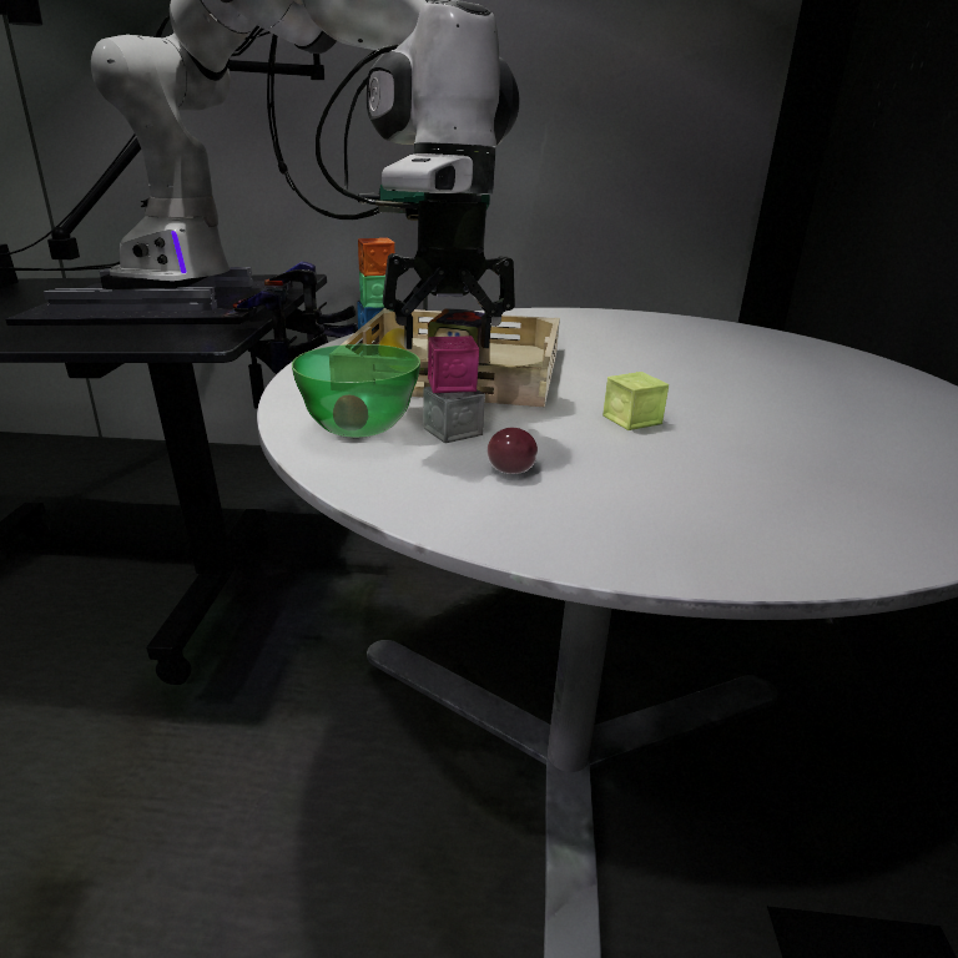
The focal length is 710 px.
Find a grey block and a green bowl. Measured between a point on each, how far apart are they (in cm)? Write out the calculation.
Grey block: at (465, 413), depth: about 83.2 cm
Green bowl: at (334, 393), depth: about 78.2 cm
Offset across the image: about 14.9 cm
Depth offset = 83.2 - 78.2 = 5.0 cm
Distance = sqrt(offset across the image^2 + depth offset^2) = sqrt(14.9^2 + 5.0^2) = 15.7 cm
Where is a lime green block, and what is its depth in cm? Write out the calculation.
Pixel: (640, 393)
Edge pixels: (604, 397), (665, 404)
Apparent size = sqrt((665 - 604)^2 + (404 - 397)^2) = 61 px
Real size: about 7.5 cm
Depth = focal length * real size / apparent size = 710 * 7.5 / 61 = 87.3 cm
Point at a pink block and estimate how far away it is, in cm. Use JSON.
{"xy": [454, 371], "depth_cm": 82.2}
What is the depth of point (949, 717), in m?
1.23
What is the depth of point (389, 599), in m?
1.79
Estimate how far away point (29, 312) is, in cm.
134.9
